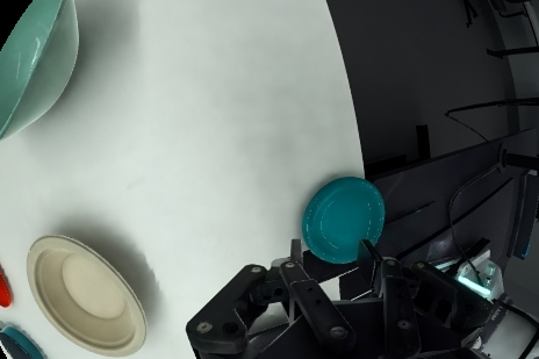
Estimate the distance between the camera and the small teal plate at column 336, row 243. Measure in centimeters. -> approximately 23.8 cm
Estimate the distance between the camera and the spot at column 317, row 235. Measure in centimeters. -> approximately 22.5 cm
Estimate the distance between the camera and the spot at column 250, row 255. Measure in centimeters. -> approximately 21.4 cm
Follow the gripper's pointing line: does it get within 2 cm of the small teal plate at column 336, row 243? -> no
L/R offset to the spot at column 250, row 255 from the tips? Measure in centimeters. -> 7.0 cm to the left
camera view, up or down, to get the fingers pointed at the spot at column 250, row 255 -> down
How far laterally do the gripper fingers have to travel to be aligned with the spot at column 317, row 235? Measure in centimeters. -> 0.2 cm to the left
